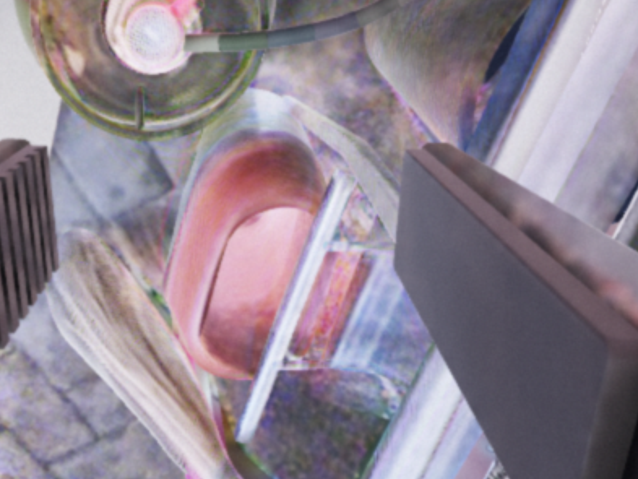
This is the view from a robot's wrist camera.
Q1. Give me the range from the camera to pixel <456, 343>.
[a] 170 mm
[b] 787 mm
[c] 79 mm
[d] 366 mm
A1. [c]

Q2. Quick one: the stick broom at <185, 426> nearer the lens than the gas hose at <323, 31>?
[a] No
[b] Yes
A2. [a]

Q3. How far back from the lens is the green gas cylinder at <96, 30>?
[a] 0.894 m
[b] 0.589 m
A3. [b]

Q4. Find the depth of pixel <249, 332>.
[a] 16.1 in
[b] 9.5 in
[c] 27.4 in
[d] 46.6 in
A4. [c]

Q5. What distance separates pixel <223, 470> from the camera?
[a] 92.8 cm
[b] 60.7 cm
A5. [b]

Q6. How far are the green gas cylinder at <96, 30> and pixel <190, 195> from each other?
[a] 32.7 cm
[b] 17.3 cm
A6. [b]

